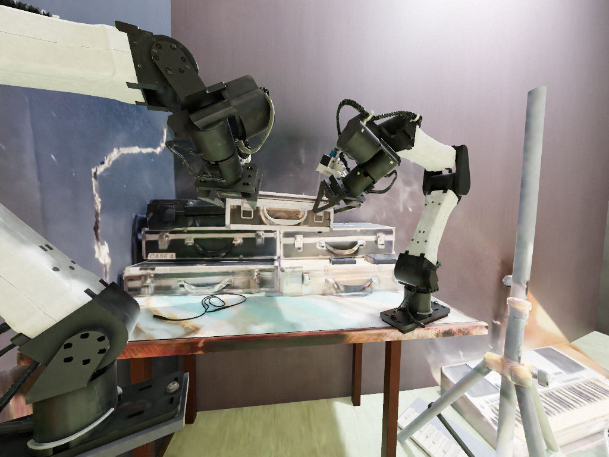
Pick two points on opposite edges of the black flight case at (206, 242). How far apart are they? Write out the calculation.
Actual size ≈ 48.2 cm
Endpoints: (142, 243), (280, 242)
Apparent size = √((280 - 142)² + (243 - 242)²) = 138 px
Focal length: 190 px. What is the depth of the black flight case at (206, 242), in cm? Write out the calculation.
Distance = focal length · actual size / apparent size = 190 · 48.2 / 138 = 66.4 cm
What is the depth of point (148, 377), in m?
0.622
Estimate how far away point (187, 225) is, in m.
0.691
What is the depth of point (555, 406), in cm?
94.6
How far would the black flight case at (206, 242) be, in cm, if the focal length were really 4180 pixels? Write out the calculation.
Distance = focal length · actual size / apparent size = 4180 · 48.2 / 138 = 1460.0 cm
